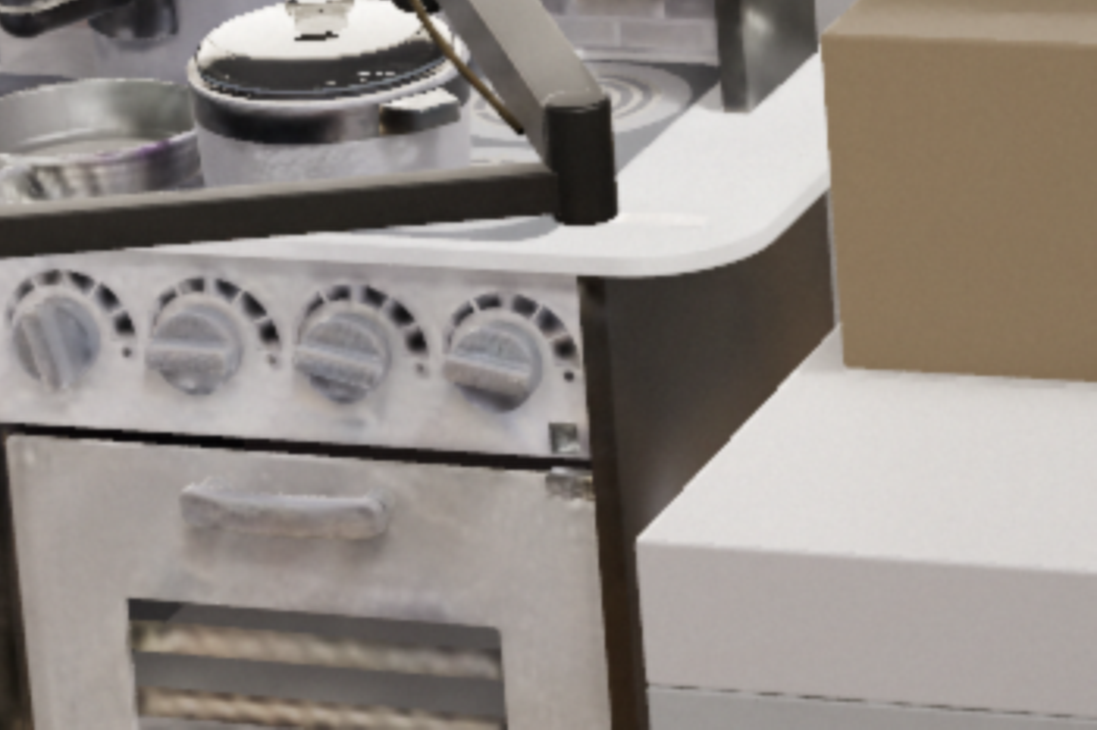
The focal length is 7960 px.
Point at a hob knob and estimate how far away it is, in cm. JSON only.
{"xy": [64, 336], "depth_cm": 356.5}
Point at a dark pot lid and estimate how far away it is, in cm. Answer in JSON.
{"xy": [280, 45], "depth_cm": 351.5}
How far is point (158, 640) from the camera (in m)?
3.623
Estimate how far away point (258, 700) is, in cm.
361.0
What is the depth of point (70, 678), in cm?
364.3
